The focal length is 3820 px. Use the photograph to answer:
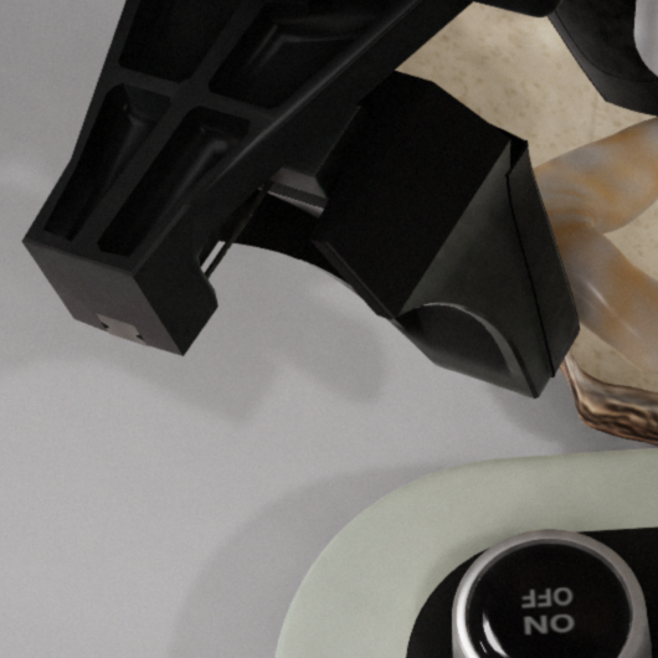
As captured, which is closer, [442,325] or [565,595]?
[442,325]

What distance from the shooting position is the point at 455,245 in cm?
52.9

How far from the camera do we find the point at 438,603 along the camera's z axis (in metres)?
0.65

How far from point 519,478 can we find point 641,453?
22 mm

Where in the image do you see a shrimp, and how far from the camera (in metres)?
(582,211), 0.596 metres

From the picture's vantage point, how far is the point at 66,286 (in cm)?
51.6

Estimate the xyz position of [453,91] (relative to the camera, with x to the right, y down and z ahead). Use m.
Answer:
(0.023, -0.045, 0.718)

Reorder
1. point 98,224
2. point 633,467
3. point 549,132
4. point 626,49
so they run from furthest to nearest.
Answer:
point 549,132
point 633,467
point 626,49
point 98,224

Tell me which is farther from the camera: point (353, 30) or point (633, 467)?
point (633, 467)

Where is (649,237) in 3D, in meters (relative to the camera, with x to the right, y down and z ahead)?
(0.059, -0.017, 0.699)

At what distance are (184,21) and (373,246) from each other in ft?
0.14

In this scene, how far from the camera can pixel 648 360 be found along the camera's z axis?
58.7 centimetres

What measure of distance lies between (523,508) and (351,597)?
3.4 centimetres

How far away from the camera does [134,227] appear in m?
0.51

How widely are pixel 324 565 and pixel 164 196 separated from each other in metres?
0.15

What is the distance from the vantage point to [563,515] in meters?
0.66

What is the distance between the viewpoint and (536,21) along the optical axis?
72.5cm

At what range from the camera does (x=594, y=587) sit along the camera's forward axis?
2.054 feet
